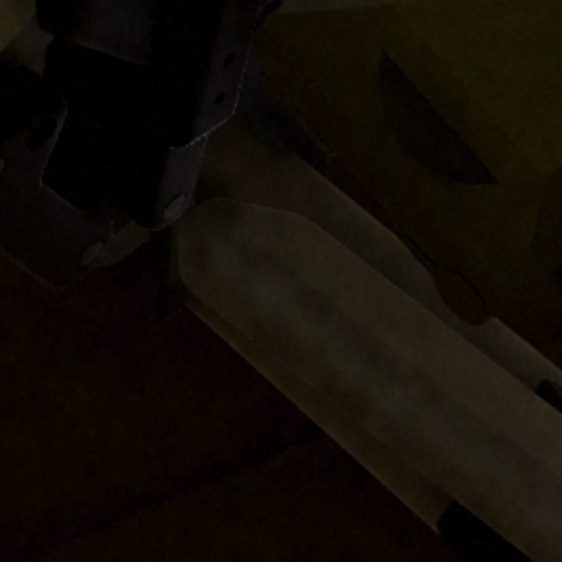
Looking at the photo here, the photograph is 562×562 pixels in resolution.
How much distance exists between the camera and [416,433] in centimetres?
48.8

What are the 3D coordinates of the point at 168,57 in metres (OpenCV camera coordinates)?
(-0.017, -0.033, 0.507)

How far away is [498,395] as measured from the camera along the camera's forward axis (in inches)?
20.01

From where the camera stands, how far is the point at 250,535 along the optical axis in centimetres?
59.2

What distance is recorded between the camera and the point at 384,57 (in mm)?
384

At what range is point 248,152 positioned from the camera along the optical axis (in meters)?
0.569

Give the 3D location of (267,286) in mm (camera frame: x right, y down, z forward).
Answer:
(-2, 1, 493)

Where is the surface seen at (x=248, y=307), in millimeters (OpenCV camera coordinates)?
(-5, 4, 494)

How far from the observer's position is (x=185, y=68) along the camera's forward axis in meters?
0.504

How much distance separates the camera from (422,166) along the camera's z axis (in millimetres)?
387

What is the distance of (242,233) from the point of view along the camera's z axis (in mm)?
498

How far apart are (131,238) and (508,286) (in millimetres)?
169

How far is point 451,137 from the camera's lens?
15.12 inches
